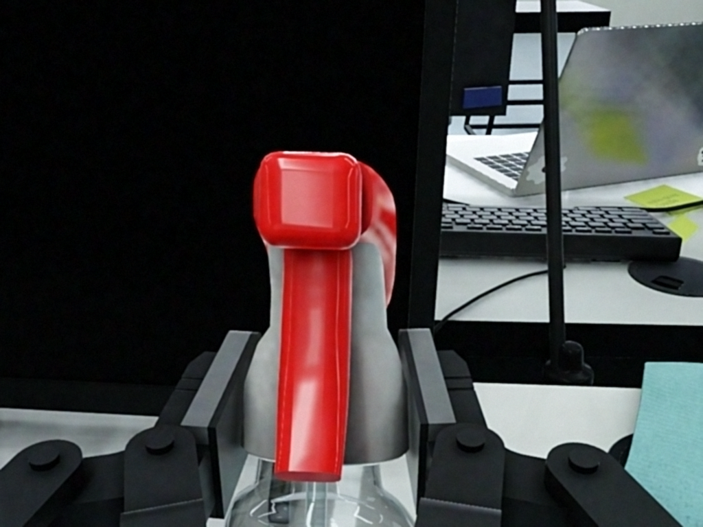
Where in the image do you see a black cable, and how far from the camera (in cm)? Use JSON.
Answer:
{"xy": [441, 322], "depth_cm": 63.5}

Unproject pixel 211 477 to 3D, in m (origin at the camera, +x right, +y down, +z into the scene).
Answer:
(-0.026, 0.040, 0.144)

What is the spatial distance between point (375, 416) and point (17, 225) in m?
0.331

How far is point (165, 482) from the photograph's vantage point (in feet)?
0.412

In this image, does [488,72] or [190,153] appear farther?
[488,72]

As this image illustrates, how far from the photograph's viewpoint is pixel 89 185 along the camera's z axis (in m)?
0.403

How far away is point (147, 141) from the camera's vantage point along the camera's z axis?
38.9 centimetres

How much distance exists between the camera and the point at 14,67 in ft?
1.247

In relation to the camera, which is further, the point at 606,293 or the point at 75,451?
the point at 606,293

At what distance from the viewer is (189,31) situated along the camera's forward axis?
36.4cm

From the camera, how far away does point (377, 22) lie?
353 mm

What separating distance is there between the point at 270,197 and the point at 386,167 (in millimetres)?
267

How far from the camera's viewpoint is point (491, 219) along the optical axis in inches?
30.51

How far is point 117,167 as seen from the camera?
0.397 m

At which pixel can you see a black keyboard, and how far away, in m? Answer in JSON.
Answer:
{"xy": [612, 242], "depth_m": 0.727}

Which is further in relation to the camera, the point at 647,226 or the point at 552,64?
the point at 647,226

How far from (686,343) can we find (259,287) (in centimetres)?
39.8

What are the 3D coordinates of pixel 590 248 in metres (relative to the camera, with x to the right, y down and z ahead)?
(0.227, -0.014, 0.731)

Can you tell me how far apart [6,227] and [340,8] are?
8.54 inches
